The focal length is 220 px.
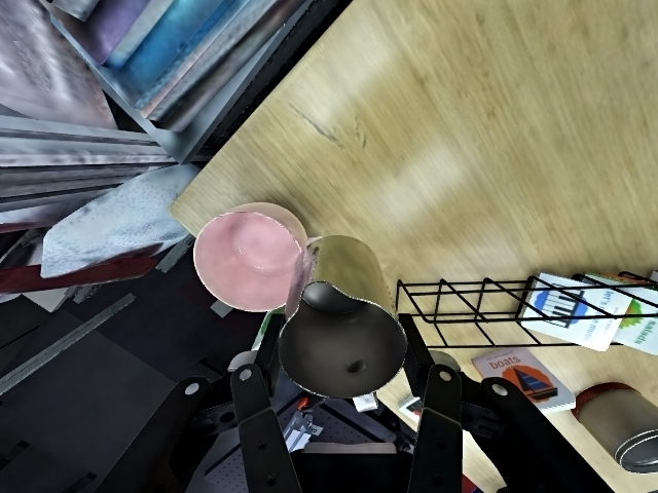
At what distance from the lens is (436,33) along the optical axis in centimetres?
24.2

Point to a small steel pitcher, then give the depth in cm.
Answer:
(332,356), 15.8 cm

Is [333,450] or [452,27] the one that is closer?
[333,450]

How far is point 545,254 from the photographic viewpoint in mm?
333

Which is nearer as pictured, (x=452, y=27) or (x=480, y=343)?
(x=452, y=27)

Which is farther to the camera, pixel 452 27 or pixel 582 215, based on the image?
pixel 582 215

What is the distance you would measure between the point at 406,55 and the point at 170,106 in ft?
0.909

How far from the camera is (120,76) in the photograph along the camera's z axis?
227mm

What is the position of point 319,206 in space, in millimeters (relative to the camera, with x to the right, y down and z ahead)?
(-14, -56, 314)

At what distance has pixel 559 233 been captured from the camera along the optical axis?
1.052 ft

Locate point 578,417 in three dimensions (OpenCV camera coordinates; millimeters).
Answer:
(487, 335, 438)

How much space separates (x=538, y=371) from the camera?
0.351 metres

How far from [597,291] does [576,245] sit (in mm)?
66

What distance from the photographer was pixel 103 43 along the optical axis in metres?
0.202

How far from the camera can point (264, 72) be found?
0.423 meters

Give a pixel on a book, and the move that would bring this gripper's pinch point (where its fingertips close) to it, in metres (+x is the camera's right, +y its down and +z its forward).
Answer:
(192, 76), offset (-0.157, -0.235, 0.102)

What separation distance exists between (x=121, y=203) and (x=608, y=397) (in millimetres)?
870

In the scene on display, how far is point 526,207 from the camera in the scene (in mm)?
308

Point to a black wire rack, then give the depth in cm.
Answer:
(416, 294), 30.1 cm

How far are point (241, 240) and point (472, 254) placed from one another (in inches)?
13.55
